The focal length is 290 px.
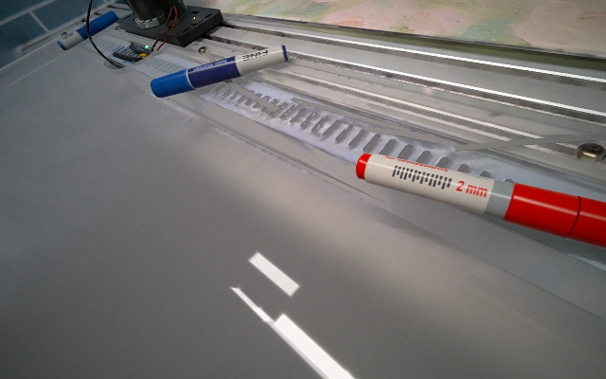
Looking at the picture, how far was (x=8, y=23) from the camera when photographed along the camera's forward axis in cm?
50.7

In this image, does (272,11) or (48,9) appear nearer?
(272,11)

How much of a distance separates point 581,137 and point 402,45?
146mm

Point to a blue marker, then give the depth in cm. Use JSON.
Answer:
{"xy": [70, 44], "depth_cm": 46.3}

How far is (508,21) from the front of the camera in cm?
22.7

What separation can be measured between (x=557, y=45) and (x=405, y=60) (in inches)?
3.82

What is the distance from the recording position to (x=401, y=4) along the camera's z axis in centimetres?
28.8

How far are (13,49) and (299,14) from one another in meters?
0.557

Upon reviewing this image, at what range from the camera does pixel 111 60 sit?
41.0 centimetres

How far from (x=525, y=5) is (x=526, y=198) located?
0.213 meters

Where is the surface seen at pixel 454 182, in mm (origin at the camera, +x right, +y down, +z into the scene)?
(69, -3, 131)

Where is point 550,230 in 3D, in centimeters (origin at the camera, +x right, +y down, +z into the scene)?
(10.0, 1.7, 11.6)

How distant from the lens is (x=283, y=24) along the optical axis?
339 mm

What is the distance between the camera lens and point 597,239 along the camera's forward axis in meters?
0.108

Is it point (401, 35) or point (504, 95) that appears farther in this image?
point (401, 35)

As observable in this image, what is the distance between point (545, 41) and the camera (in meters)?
0.202

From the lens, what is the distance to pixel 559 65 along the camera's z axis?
0.185 metres

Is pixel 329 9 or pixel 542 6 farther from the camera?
pixel 329 9
